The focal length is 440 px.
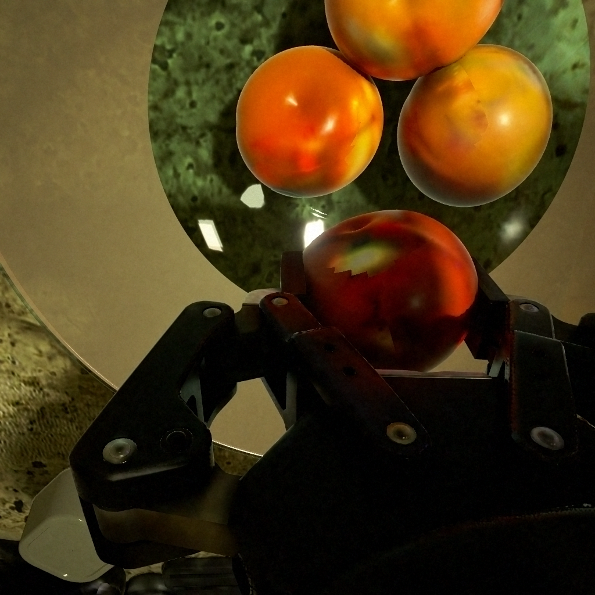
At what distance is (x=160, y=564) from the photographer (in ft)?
1.36

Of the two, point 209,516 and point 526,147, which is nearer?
point 209,516

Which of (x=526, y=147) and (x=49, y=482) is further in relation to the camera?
(x=49, y=482)

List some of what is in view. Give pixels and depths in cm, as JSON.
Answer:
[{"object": "yellow orange fruit", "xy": [495, 90], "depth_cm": 15.8}, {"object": "orange red fruit", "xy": [316, 140], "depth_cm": 16.7}]

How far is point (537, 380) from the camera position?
9.0 cm

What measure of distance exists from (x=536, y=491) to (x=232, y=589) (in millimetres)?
433

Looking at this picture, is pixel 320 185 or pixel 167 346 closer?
pixel 167 346

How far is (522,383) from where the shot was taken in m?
0.09

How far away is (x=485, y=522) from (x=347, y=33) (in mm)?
162

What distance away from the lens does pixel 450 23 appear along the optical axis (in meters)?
0.14

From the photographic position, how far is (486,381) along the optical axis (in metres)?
0.10

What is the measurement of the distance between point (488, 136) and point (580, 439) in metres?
0.12

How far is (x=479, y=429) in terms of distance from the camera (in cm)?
8.6

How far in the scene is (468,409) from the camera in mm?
91

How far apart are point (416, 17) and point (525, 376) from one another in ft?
0.40

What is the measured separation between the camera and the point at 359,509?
70 mm

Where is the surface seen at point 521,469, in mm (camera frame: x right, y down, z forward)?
(39, 30, 76)

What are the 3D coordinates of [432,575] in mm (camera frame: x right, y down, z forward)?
(13, 26, 41)
